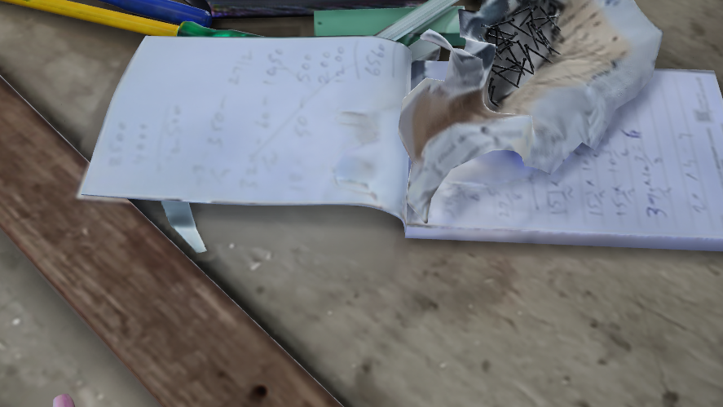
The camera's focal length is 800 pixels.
Measured from the camera, the crumpled torn packet @ (543, 34) is 16.0 in away.
The distance between the lens and point (49, 109) is 16.3 in.
Subtracting the depth of point (477, 119) from that of the thin pale rod @ (420, 18) gives 3.4 in.
The distance separating point (535, 158) and point (73, 196) is roughly 8.2 in.
Measured from the camera, the long wooden batten @ (186, 366) is 12.4 in away.
Relative to the camera, point (535, 158) sits at a depth of 14.0 in.
From the camera's viewpoint, the closer of point (229, 75) and point (412, 397) is point (412, 397).
Point (696, 46) is farther from the camera than point (73, 196) by 3.3 in.
